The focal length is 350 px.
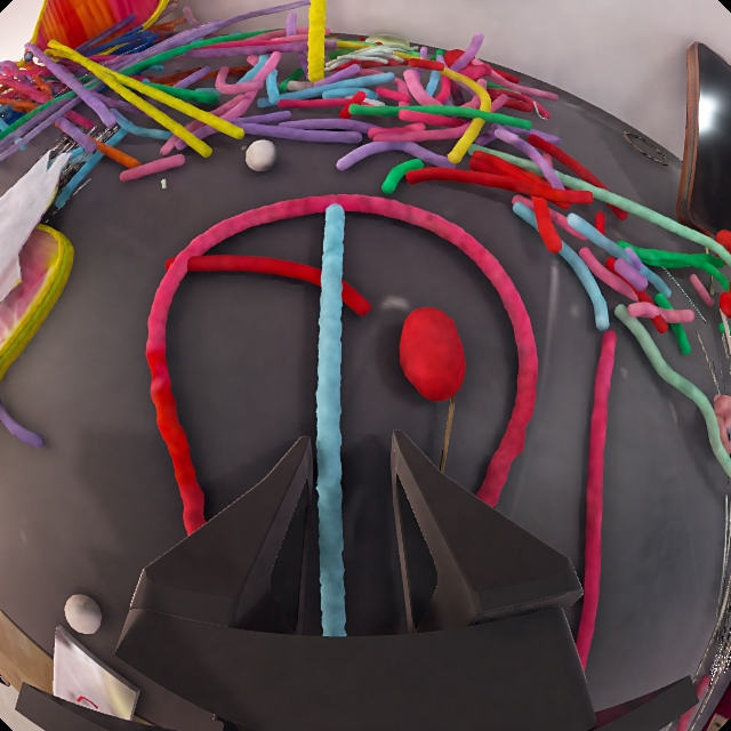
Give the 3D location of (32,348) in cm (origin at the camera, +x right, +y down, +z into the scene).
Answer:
(-17.8, -0.9, 12.7)

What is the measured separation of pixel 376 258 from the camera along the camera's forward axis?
0.477 feet

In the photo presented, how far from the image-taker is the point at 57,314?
133mm

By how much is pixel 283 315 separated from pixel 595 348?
0.462 feet

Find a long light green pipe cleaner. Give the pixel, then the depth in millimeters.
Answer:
(704, 241), 130 millimeters

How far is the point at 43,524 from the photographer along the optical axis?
4.10 inches

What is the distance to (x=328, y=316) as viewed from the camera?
0.394 ft

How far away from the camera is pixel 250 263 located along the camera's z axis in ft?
0.441

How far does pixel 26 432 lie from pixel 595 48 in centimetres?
44.7

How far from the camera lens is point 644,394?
5.28 inches

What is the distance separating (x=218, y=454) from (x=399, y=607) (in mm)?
89

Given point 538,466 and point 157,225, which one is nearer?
point 538,466

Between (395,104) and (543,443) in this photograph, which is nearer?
(543,443)

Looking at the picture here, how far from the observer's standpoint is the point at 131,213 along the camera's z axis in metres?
0.150

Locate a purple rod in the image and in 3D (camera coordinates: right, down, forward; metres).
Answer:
(300, 123), at (-0.036, -0.137, 0.163)

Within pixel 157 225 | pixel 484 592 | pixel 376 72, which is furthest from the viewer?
pixel 376 72

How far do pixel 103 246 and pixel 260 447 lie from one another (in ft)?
0.465

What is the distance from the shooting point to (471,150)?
0.164 m

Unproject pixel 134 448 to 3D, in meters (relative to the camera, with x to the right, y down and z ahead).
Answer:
(-0.095, 0.034, 0.119)

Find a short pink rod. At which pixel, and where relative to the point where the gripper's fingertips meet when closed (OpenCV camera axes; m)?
[152,166], offset (-0.118, -0.144, 0.035)
